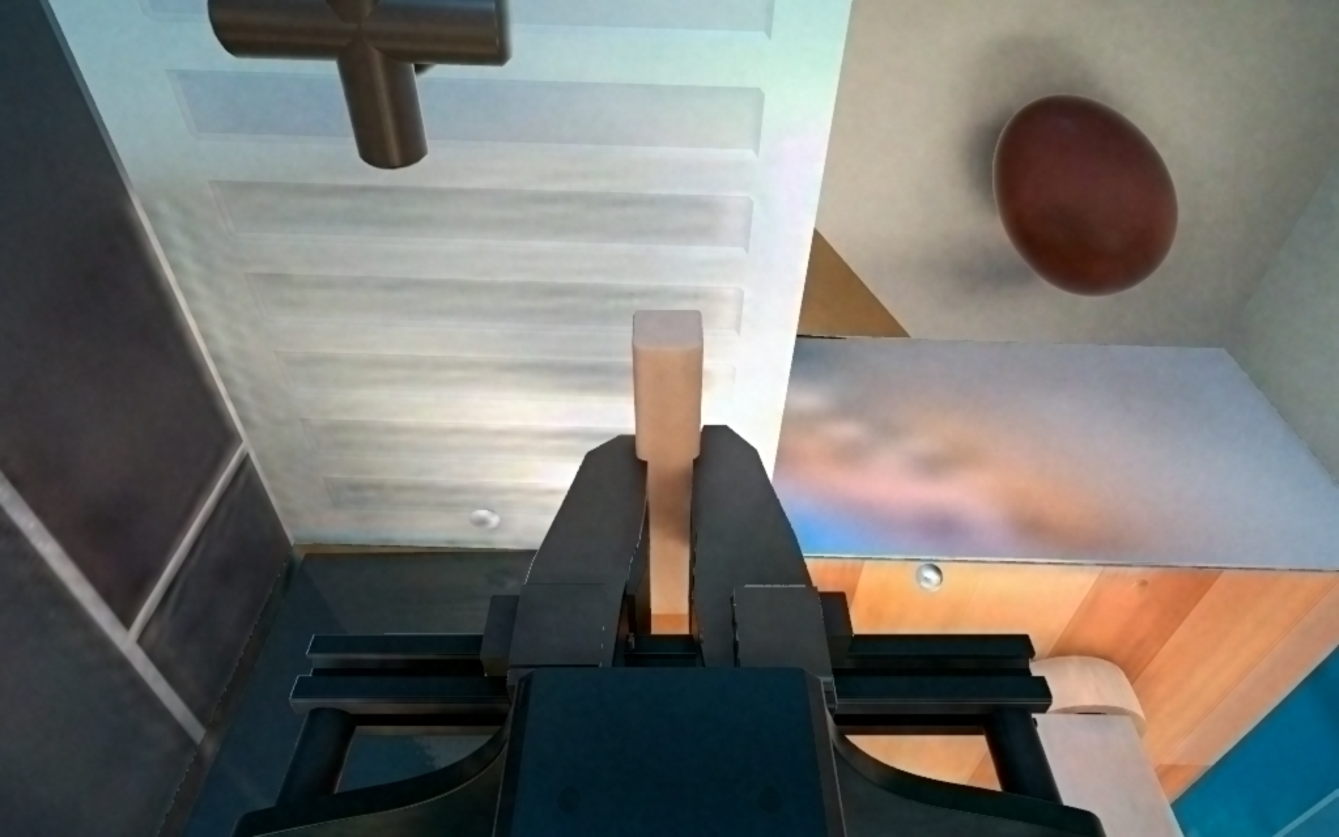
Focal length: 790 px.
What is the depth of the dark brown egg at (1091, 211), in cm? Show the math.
Real size ≈ 5.5 cm
Endpoints: (1036, 99), (1130, 289)
Size in the image = √((1130 − 1036)² + (289 − 99)²) = 212 px
Distance from the camera = focal length × real size ÷ size in the image = 790 × 5.5 ÷ 212 = 20.5 cm
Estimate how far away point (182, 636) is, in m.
0.150
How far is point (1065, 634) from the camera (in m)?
0.217
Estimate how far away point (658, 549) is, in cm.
14.4
